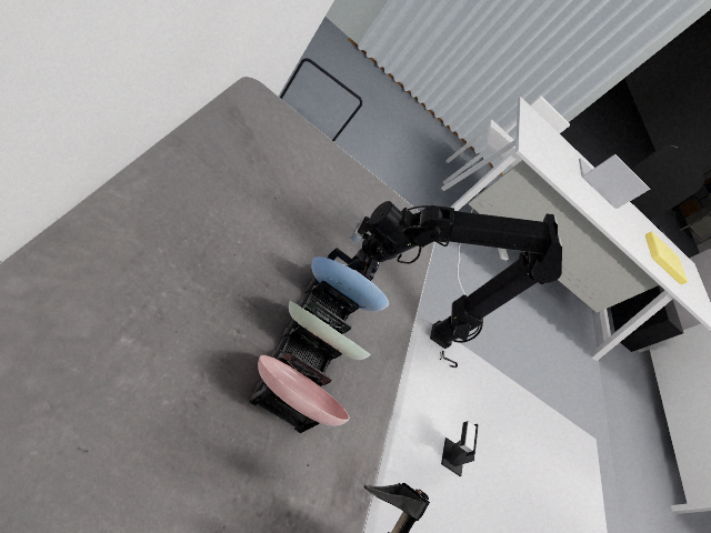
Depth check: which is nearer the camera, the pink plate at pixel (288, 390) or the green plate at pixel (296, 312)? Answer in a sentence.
The pink plate is in front.
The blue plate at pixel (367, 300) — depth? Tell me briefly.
About 917 mm from the camera.
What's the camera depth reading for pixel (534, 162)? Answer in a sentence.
It's about 2360 mm away.
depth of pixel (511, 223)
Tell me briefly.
Depth: 874 mm.
